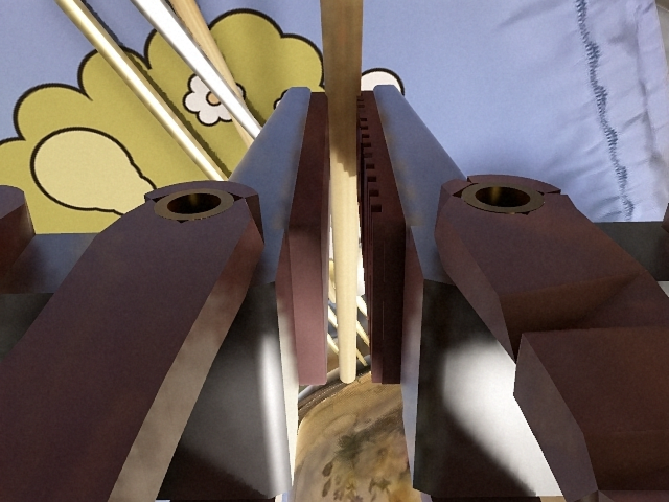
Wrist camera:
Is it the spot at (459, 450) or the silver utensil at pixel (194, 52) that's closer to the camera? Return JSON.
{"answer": "spot at (459, 450)"}

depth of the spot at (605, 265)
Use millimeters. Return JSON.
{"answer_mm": 34}

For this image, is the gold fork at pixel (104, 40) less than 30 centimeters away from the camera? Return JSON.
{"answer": true}

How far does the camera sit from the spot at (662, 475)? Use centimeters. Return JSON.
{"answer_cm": 2.2}

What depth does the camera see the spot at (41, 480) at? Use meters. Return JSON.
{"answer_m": 0.021}

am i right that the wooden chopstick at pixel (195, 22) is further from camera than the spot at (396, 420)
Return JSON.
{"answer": false}

